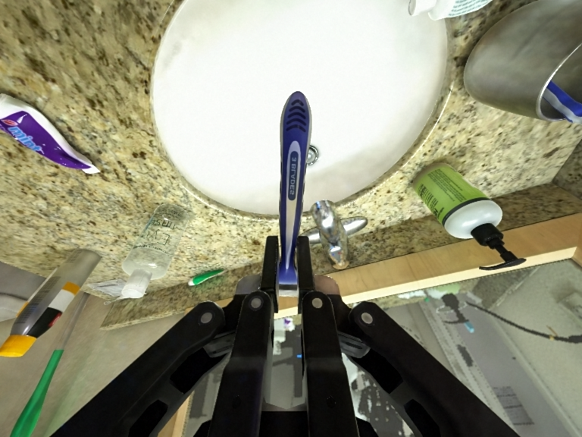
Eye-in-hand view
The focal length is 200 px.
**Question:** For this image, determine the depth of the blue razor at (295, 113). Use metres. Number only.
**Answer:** 0.099

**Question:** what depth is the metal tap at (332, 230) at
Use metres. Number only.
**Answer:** 0.324

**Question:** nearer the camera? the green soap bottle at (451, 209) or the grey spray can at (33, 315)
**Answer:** green soap bottle

